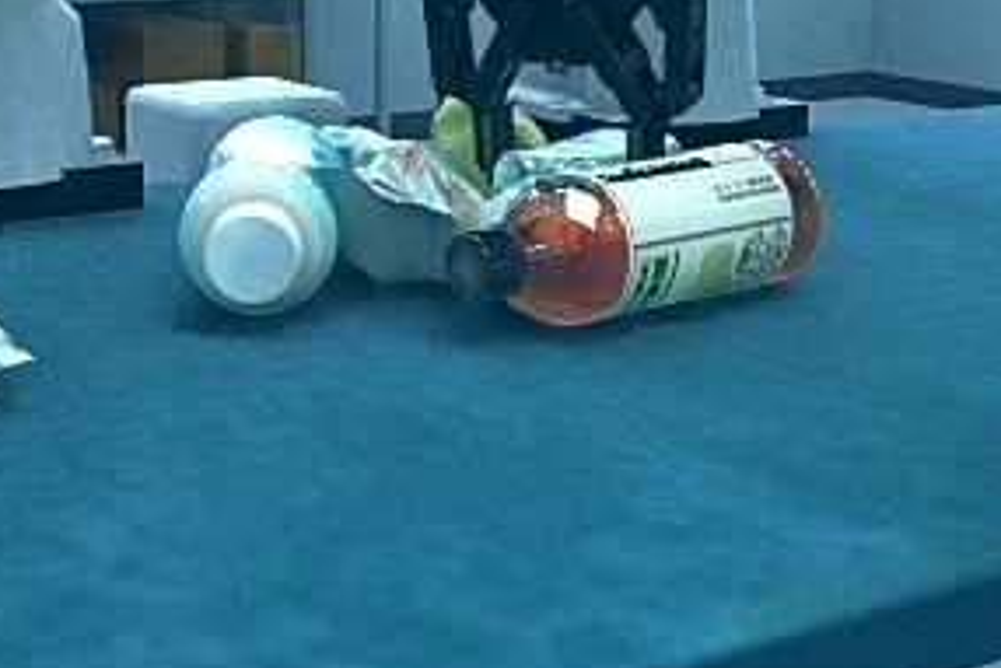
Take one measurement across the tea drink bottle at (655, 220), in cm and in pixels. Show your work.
True size: about 6.4 cm
Opposite edges: (644, 160), (671, 303)
Size in the image = sqrt((671 - 644)^2 + (303 - 160)^2) = 146 px
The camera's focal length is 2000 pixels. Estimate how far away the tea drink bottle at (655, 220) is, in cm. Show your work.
Depth = focal length * true size / size in the image = 2000 * 6.4 / 146 = 87.7 cm
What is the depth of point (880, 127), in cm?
142.1
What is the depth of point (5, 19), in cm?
103.5
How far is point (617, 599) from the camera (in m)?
0.564
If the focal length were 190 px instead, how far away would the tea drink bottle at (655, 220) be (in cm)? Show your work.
Depth = focal length * true size / size in the image = 190 * 6.4 / 146 = 8.3 cm
